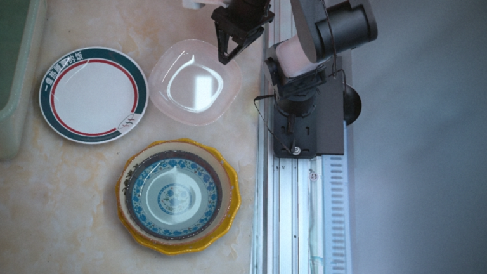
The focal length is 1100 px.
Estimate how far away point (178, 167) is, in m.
1.750
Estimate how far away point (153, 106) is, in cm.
182.2
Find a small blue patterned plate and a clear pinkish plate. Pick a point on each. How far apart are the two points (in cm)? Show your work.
Small blue patterned plate: at (188, 202), depth ~ 172.6 cm
Clear pinkish plate: at (191, 98), depth ~ 177.3 cm
Offset in the image plane ~ 16.3 cm
Depth offset = 177.3 - 172.6 = 4.7 cm
Total distance = sqrt(offset in the image plane**2 + depth offset**2) = sqrt(16.3**2 + 4.7**2) = 17.0 cm
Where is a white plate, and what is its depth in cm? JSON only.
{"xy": [95, 96], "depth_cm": 182.2}
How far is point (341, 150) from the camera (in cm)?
178.6
